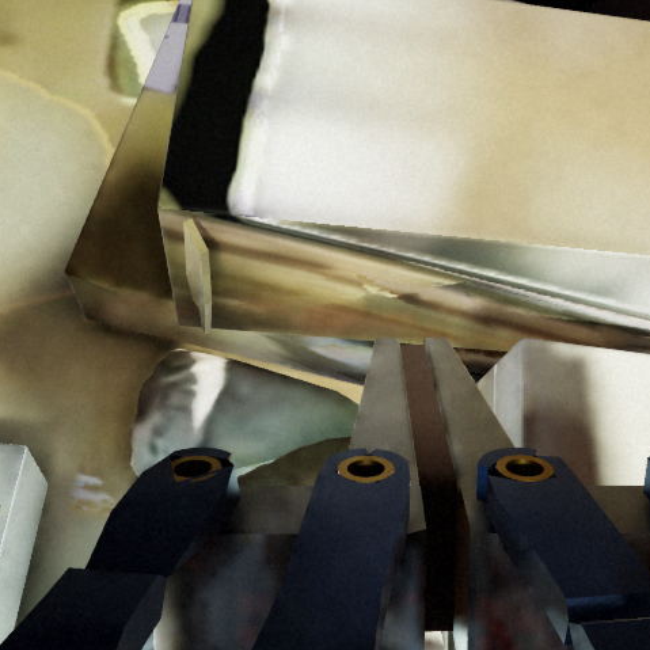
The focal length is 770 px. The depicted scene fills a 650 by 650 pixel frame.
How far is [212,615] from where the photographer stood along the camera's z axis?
3.28 inches

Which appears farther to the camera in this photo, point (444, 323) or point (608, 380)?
point (444, 323)

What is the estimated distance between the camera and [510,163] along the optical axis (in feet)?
0.62

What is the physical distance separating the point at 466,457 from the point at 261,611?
3.0cm

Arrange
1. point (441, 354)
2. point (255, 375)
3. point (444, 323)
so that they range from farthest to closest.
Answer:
point (255, 375) → point (444, 323) → point (441, 354)

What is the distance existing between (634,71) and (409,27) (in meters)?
0.06

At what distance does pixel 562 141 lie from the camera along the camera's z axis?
0.633 feet

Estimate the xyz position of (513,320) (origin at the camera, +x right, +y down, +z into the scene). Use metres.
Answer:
(0.056, -0.001, 0.228)

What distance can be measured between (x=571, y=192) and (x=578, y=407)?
55mm

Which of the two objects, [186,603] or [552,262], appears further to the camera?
[552,262]

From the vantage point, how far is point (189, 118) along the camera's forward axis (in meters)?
0.18

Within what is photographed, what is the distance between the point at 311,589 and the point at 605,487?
0.133 ft

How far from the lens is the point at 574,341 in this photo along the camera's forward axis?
0.24m

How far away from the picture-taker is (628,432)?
167mm

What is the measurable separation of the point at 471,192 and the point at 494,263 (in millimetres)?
20

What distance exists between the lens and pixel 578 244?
7.19 inches

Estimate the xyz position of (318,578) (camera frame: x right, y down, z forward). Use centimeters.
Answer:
(0.0, 2.1, 6.5)

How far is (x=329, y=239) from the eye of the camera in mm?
184

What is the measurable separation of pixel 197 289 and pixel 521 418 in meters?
0.09

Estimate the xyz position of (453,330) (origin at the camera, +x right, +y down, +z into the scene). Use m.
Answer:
(0.040, 0.002, 0.237)

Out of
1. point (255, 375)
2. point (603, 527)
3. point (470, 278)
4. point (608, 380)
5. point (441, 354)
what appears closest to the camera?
point (603, 527)

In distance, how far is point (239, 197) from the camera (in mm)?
177

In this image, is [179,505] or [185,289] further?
[185,289]
